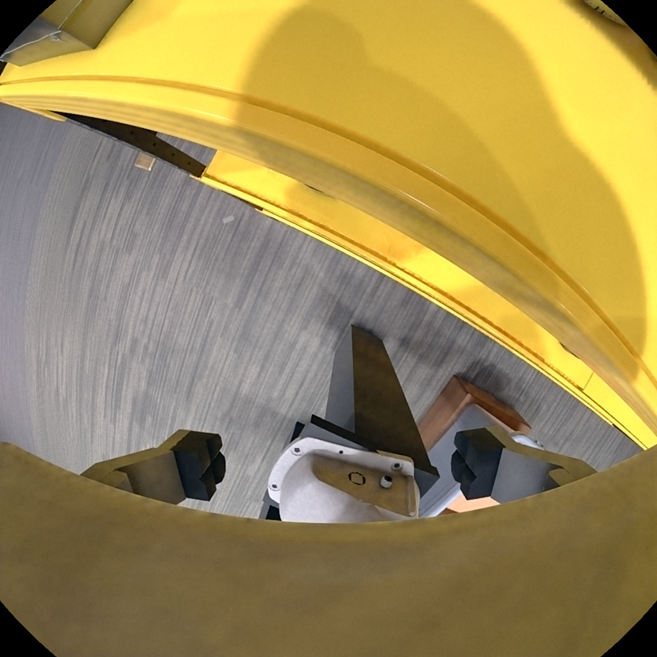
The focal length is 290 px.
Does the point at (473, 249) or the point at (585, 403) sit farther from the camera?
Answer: My answer is the point at (585, 403).
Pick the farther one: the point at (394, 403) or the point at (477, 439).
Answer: Probably the point at (394, 403).
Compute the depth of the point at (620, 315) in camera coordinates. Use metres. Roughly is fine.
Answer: Looks like 0.07 m.
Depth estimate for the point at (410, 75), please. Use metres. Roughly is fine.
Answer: Looks like 0.06 m.
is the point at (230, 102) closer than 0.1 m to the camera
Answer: yes
